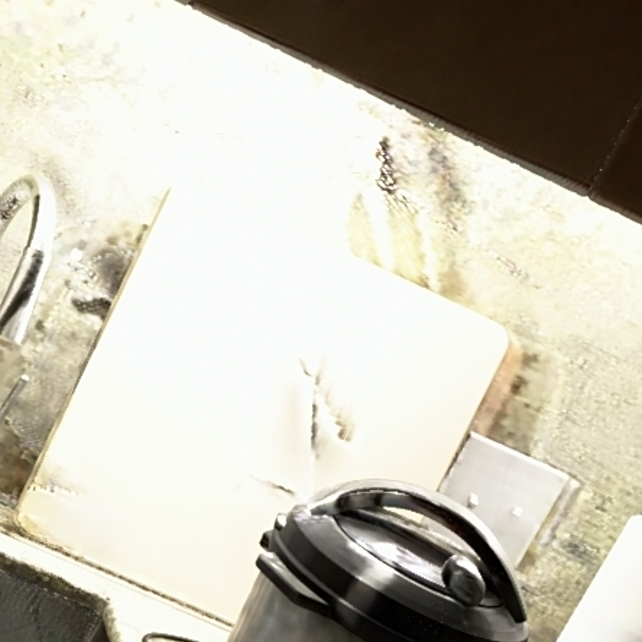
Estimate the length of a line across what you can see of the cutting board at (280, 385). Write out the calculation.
Physical span ≈ 38.1 cm
Edge pixels: (178, 601), (344, 253)
Span in pixels = √((344 - 178)² + (601 - 253)²) = 386 px
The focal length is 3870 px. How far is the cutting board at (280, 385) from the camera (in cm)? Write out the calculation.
Depth = focal length · physical span / span in pixels = 3870 · 38.1 / 386 = 382.0 cm
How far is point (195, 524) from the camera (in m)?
3.819
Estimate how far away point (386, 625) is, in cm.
335.4
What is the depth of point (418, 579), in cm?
337.8
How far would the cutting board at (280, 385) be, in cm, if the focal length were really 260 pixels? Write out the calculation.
Depth = focal length · physical span / span in pixels = 260 · 38.1 / 386 = 25.7 cm
